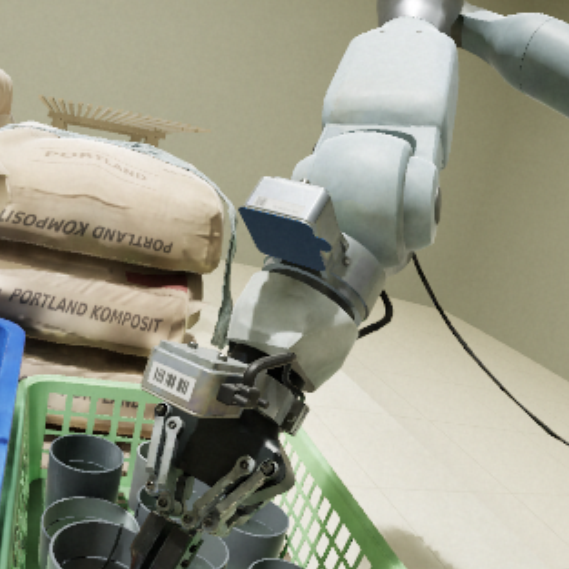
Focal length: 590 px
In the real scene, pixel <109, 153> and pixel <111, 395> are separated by 32.5 centimeters, point to point.
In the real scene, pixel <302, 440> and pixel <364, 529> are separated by 17.3 centimeters, point to point.
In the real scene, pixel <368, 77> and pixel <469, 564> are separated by 93.5 centimeters, point to point.
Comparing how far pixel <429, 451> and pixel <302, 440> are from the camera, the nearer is pixel <302, 440>.
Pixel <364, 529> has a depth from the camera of 50.3 centimeters.
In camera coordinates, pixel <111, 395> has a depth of 68.5 centimeters.
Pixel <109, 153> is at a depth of 76.9 centimeters.
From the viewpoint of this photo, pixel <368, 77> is 44.8 centimeters away.
